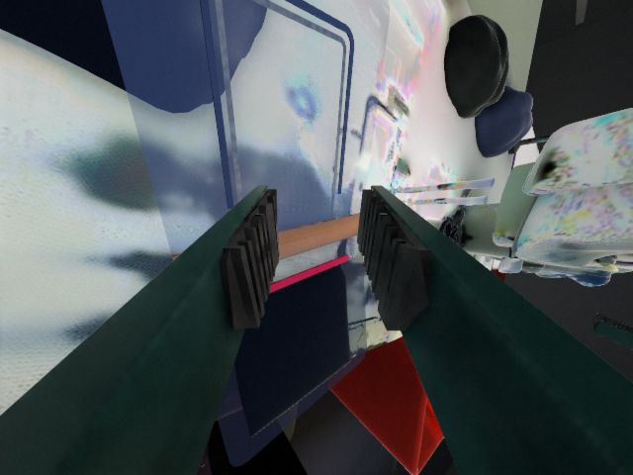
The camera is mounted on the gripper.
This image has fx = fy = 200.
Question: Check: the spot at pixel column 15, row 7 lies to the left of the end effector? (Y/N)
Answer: Y

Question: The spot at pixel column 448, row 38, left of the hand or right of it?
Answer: right

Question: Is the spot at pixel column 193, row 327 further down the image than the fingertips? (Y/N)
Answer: Y

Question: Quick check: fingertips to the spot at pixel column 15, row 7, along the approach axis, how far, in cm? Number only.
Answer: 4.0

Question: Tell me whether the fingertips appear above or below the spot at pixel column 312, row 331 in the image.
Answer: above

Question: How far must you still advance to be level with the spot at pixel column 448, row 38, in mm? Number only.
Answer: 354

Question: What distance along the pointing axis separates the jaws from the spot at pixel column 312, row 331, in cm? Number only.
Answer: 6.1

